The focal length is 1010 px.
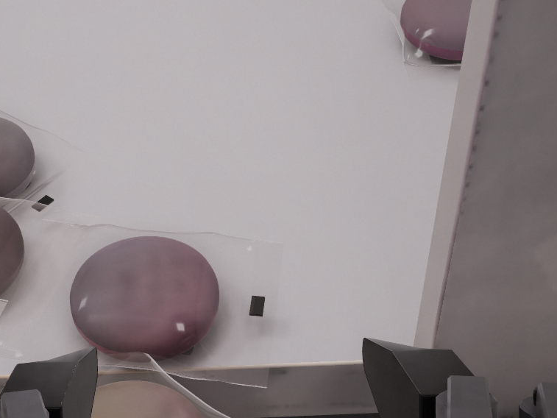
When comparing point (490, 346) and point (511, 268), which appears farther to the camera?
point (490, 346)

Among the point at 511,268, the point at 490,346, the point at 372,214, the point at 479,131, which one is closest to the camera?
the point at 479,131

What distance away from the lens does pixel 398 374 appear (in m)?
0.194

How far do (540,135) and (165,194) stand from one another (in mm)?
164

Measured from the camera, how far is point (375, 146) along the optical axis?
1.237ft

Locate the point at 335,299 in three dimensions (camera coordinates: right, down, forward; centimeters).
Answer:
(1.8, 2.9, 32.2)

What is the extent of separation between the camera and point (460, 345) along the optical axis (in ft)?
0.888

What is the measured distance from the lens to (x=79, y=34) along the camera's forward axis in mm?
428

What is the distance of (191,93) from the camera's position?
0.399m

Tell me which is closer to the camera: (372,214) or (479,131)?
(479,131)

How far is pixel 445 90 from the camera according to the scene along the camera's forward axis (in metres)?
0.403

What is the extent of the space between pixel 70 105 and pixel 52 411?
238mm

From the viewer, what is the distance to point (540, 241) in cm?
24.6

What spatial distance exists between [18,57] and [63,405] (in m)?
0.270

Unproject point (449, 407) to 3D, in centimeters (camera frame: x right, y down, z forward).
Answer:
(2.4, 2.8, 14.6)

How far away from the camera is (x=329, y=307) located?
12.58 inches

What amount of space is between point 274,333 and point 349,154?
89 mm

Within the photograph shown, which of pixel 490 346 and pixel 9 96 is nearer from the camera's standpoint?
pixel 490 346

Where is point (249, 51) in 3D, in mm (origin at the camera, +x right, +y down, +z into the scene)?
(-12, -65, 420)

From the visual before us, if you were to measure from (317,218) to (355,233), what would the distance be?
14mm

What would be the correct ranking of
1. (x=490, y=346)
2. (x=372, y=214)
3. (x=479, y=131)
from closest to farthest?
(x=479, y=131), (x=490, y=346), (x=372, y=214)

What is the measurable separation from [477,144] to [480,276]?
0.043m

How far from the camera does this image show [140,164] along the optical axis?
36.7 centimetres
